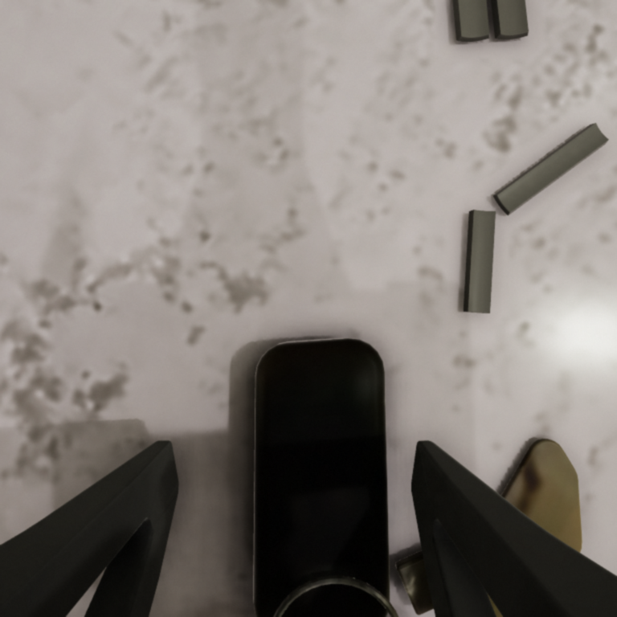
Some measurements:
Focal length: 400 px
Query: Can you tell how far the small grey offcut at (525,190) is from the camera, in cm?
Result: Its depth is about 10.1 cm.
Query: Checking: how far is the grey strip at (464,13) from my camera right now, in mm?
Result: It's about 102 mm away.
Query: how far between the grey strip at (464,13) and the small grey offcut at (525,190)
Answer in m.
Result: Straight line: 0.048 m.
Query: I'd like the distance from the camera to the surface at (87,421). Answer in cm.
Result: The depth is 10.1 cm.
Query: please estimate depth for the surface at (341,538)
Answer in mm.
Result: Depth: 87 mm.
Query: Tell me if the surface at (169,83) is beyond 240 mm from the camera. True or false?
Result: false
